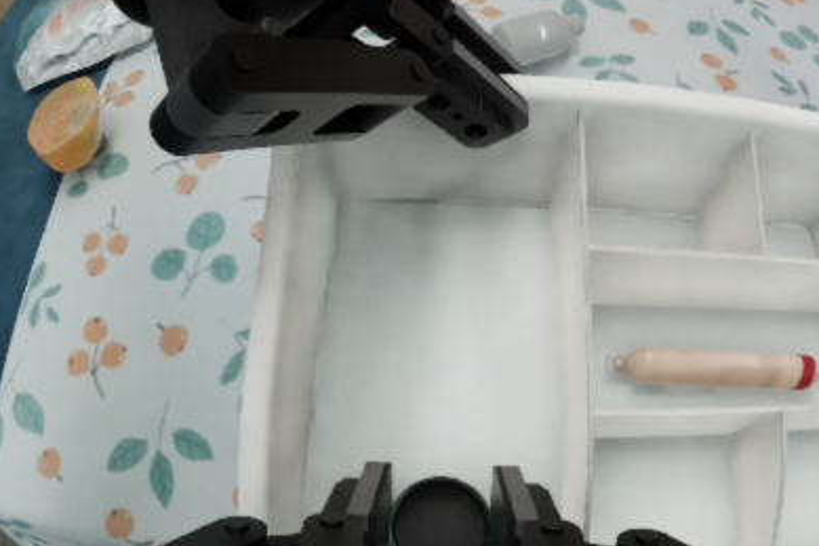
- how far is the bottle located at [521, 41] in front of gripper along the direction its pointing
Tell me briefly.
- 34.0 centimetres.
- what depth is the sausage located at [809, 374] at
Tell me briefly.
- I'd estimate 17.4 centimetres.
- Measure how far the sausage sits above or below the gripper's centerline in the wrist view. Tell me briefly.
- Offset is 2.7 centimetres up.
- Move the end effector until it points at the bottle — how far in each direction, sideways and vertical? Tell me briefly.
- You'd go 6.7 centimetres to the right and 25.5 centimetres up.
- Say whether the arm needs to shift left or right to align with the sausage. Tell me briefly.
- Right, no doubt.
